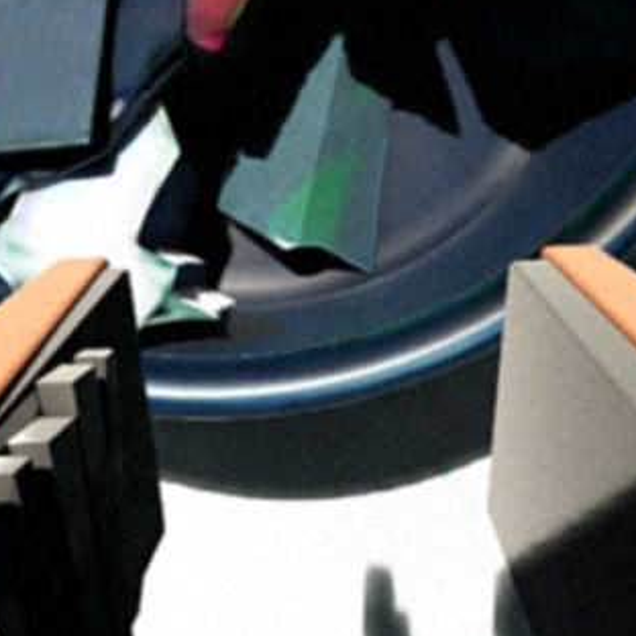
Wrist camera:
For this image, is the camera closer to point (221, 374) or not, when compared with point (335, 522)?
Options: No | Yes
Yes
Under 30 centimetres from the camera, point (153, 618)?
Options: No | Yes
Yes
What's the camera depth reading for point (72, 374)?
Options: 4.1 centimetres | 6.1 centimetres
4.1 centimetres
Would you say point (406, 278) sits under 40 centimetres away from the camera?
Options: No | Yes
Yes
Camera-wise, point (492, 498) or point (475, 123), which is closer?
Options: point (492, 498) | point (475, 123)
point (492, 498)
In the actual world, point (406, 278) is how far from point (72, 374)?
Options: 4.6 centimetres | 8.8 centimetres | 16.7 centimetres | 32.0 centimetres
16.7 centimetres
